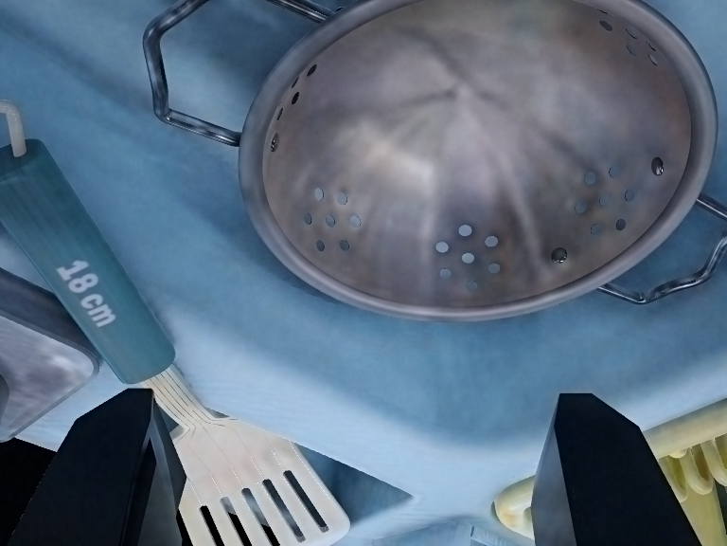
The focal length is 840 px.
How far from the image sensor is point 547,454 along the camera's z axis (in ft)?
0.38

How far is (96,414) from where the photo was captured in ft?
0.37

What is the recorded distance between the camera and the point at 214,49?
0.20 m

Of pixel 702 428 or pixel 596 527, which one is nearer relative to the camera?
pixel 596 527

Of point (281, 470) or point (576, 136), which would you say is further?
point (281, 470)

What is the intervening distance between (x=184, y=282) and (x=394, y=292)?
5.4 centimetres

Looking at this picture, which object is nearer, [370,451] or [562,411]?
[562,411]

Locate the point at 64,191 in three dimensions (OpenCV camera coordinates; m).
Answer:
(-0.053, -0.015, 0.149)

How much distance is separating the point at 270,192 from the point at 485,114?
5.9cm

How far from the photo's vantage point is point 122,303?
0.17 meters

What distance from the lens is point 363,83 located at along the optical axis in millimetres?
196

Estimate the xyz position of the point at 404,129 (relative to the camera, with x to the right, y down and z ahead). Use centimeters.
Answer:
(1.0, -3.6, 20.9)

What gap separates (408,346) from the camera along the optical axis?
24.0cm

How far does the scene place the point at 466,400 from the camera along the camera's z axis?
239 mm

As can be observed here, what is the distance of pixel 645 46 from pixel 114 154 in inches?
4.72

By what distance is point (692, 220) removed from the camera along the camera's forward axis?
22.2cm
